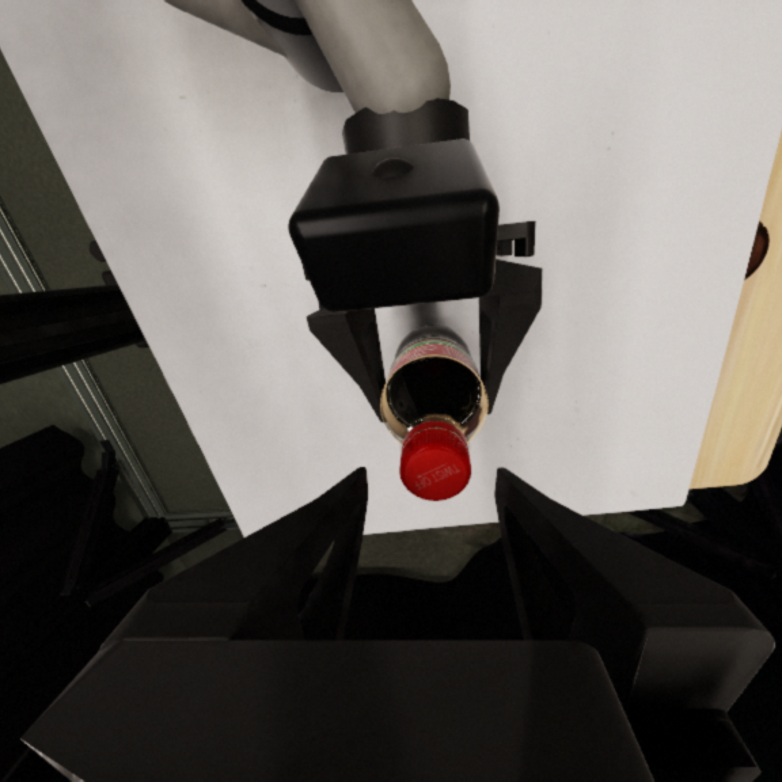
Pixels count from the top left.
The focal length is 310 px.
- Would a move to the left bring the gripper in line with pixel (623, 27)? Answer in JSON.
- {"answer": false}
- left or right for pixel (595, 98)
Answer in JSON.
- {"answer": "right"}
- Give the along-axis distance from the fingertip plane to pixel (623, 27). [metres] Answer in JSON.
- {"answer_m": 0.162}
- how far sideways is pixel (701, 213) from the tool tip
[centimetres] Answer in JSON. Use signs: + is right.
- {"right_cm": 19.9}
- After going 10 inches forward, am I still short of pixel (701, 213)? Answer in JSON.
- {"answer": false}
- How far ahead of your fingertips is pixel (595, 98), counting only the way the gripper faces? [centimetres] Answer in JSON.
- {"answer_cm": 16.2}
